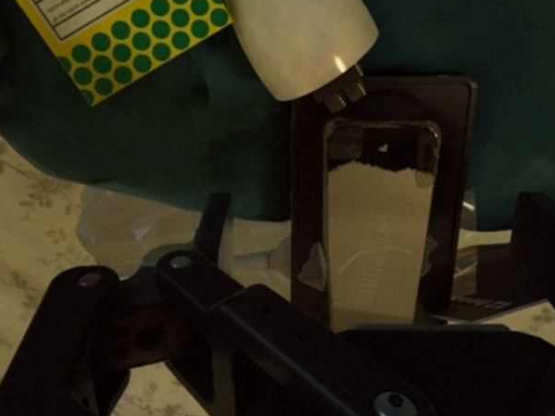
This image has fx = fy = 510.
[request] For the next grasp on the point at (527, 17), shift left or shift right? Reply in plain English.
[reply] Going by the photo, right.
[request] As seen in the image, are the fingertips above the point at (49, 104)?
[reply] No.
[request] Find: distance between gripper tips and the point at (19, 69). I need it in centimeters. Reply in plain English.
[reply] Roughly 13.2 cm.
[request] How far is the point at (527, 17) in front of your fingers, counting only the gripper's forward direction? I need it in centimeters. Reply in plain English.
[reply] 0.6 cm forward.
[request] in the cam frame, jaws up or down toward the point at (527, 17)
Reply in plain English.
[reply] Up, in its own frame.
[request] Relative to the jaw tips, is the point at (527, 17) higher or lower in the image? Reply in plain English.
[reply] In the image, the point at (527, 17) appears higher than the jaw tips.
